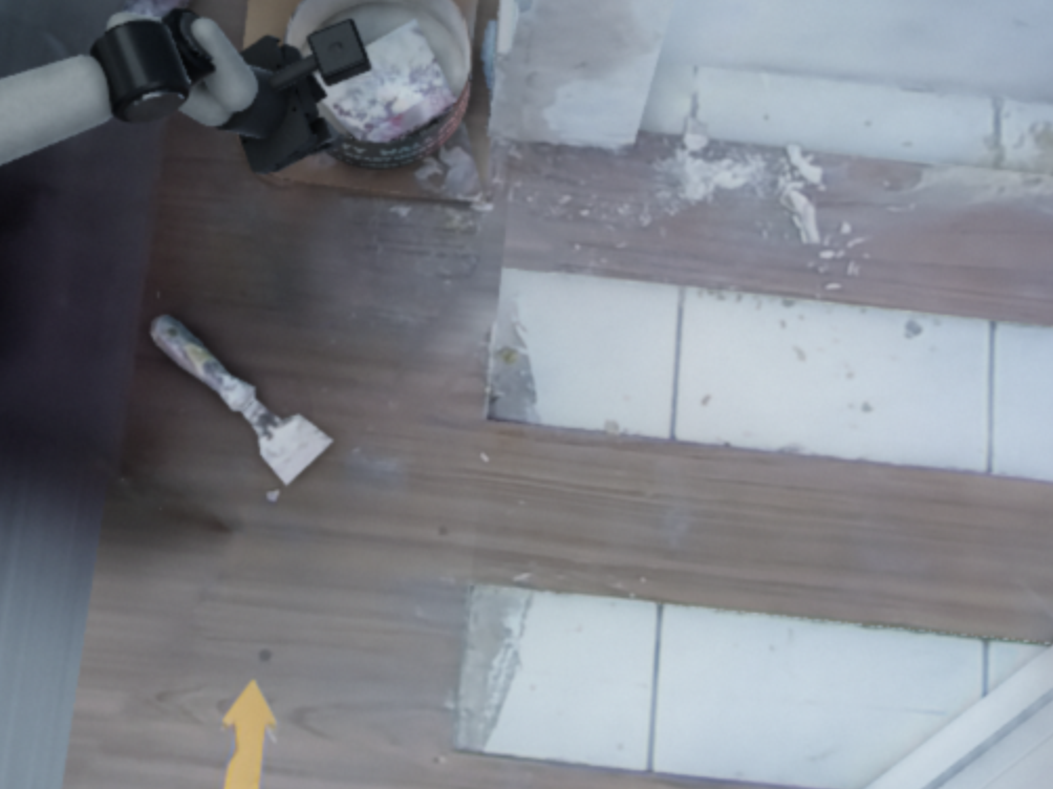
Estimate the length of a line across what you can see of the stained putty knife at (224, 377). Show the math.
Real span ≈ 19.5 cm
Endpoints: (161, 314), (310, 463)
Span in pixels = √((310 - 161)² + (463 - 314)²) = 211 px
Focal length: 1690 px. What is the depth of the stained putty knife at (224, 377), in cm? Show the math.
Depth = focal length · real span / span in pixels = 1690 · 19.5 / 211 = 156.2 cm
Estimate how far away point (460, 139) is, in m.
1.622
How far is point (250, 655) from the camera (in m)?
1.509
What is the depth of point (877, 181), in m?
1.638
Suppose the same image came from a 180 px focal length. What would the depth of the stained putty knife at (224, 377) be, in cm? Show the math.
Depth = focal length · real span / span in pixels = 180 · 19.5 / 211 = 16.6 cm
